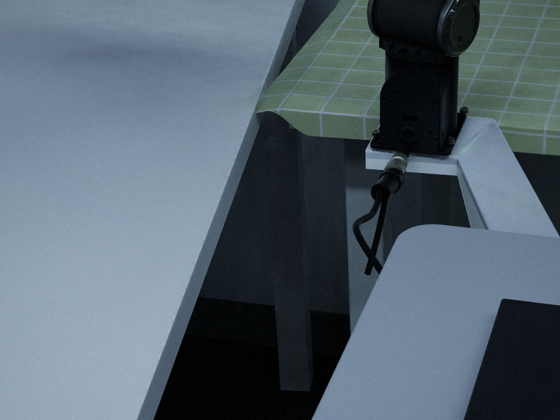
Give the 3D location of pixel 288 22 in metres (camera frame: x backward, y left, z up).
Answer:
(-1.664, -0.011, 0.234)

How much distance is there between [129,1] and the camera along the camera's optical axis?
1747 mm

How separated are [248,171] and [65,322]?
112.1 centimetres

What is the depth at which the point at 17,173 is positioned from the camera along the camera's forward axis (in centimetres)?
133.1

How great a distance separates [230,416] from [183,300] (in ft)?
3.560

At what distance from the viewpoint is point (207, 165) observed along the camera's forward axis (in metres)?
1.324

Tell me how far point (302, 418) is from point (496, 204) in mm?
974

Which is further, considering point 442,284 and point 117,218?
point 117,218

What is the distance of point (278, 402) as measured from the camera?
7.214 ft

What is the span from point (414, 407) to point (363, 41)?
0.785 m

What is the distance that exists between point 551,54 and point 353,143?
251mm

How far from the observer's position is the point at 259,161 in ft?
7.152

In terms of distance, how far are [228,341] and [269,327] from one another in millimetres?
84

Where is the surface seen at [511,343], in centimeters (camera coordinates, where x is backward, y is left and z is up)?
(-89.5, -15.6, -9.0)

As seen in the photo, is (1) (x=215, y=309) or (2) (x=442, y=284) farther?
(1) (x=215, y=309)

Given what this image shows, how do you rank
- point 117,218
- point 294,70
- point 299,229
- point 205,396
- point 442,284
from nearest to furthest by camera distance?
point 442,284 < point 117,218 < point 294,70 < point 299,229 < point 205,396

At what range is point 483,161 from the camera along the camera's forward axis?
51.23 inches

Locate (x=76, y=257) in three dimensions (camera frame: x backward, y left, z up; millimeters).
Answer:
(-1182, 180, -42)

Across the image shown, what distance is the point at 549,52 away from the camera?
1528 mm

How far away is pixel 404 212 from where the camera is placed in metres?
2.150

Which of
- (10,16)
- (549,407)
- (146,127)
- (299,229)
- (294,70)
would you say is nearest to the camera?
(549,407)

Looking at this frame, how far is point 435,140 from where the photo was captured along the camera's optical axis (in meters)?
1.284

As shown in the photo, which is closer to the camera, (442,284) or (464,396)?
(464,396)
